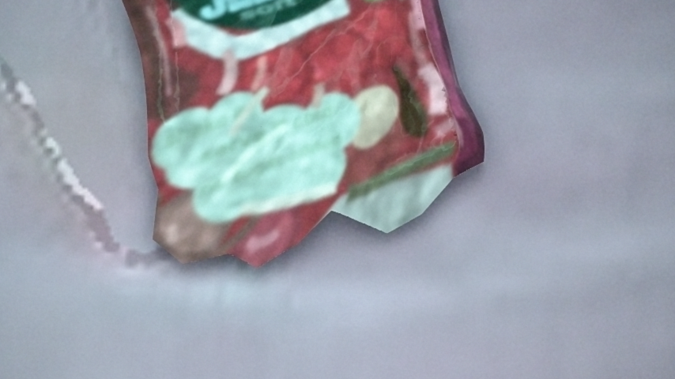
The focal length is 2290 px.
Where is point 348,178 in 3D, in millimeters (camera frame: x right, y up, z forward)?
(3, 3, 666)

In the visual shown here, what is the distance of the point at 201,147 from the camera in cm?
67.0

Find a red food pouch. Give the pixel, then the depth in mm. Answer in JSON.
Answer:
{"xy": [319, 121], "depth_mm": 664}

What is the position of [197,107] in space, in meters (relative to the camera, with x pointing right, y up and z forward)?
(-0.041, 0.024, 0.669)

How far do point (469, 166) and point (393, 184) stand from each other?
0.078 feet

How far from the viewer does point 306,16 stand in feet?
2.186

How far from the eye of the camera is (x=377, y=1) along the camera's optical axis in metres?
0.667

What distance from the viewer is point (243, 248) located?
26.52 inches

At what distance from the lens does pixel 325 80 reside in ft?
2.176

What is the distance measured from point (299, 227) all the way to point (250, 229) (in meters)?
0.014

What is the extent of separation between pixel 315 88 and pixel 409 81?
28 millimetres

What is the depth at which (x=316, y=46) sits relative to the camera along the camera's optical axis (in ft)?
2.186

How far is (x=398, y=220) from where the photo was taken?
2.227 ft

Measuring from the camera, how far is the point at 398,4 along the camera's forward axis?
0.669m
